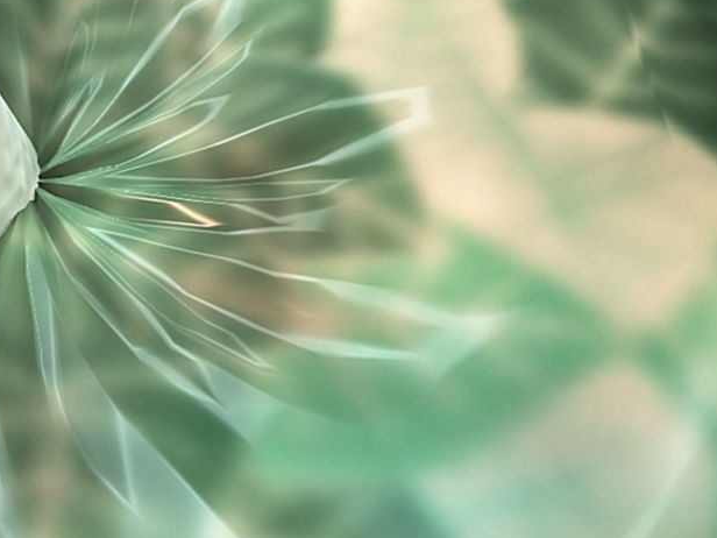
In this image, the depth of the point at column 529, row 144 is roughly 7.5 centimeters.
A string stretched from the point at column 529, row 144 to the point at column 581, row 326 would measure 1.3 centimeters.
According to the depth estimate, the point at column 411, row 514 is 6.1 centimeters from the camera.
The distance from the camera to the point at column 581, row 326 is 6.7 centimeters.
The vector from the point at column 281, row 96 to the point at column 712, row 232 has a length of 2.6 centimeters.
